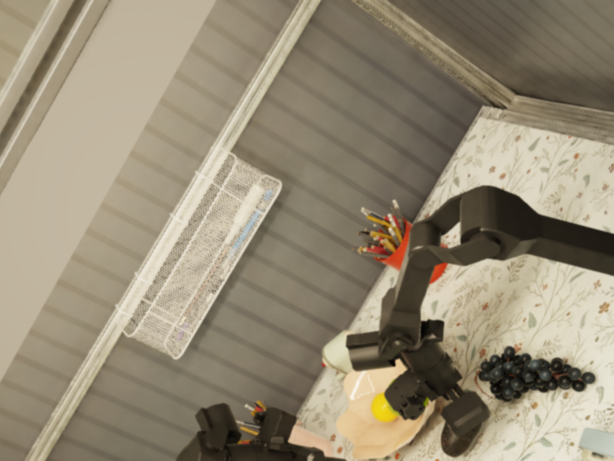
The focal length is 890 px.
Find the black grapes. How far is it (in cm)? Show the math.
Position in the image: (497, 371)
Edge pixels: (480, 367), (582, 391)
Apparent size = √((582 − 480)² + (391 − 367)²) = 105 px
True size ≈ 16.0 cm
Distance = focal length × true size ÷ apparent size = 890 × 16.0 ÷ 105 = 135.6 cm
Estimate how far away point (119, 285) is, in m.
1.74
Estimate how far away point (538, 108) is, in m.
1.76
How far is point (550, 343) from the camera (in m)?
1.39
